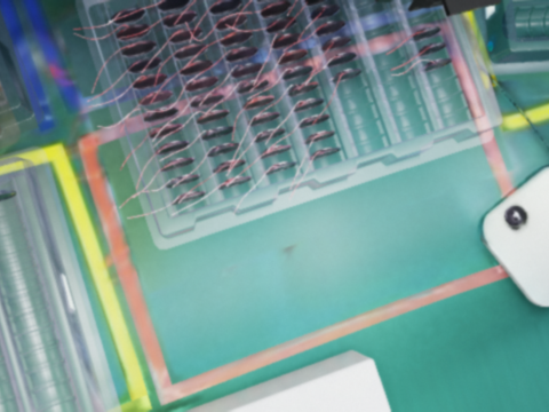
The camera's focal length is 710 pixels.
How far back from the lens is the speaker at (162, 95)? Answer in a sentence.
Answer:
From the viewpoint of this photo, the speaker at (162, 95) is 31.9 inches away.
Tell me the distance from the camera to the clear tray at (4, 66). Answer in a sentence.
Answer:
The camera sees the clear tray at (4, 66) at a depth of 30.3 inches.
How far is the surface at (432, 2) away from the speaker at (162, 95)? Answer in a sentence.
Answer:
From the surface at (432, 2) to the speaker at (162, 95) it is 12.3 inches.
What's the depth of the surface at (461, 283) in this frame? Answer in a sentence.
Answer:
The camera is separated from the surface at (461, 283) by 33.9 inches.
